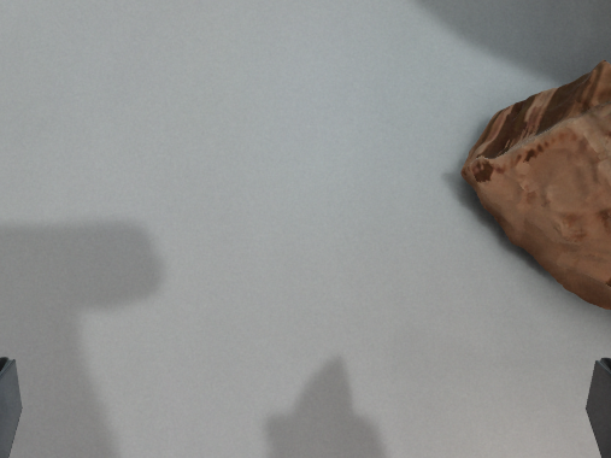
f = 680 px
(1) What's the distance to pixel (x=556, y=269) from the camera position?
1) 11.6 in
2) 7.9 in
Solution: 2)
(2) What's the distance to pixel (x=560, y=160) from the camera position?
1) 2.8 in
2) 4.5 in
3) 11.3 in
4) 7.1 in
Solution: 4)
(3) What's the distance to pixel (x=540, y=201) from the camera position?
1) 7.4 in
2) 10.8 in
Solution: 1)
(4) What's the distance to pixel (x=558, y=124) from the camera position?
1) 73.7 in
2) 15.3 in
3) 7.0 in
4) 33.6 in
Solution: 3)
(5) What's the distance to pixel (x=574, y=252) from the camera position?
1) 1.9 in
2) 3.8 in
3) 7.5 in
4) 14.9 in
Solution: 3)
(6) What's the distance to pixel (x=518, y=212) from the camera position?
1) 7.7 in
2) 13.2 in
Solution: 1)
